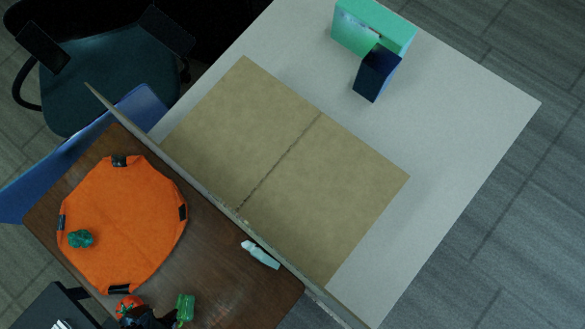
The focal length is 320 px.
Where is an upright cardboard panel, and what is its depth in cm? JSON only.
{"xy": [297, 267], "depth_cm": 57.6}
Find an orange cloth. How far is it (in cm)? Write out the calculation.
Position in the image: (127, 205)
Opposite edges: (76, 268), (166, 177)
Span in pixels = sqrt((166 - 76)**2 + (268 - 177)**2) = 128 px
Real span ~ 30.2 cm
Distance = focal length * real span / span in pixels = 320 * 30.2 / 128 = 75.5 cm
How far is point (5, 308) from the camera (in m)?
1.506
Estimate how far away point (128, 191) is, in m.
0.800
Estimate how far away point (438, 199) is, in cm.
86.1
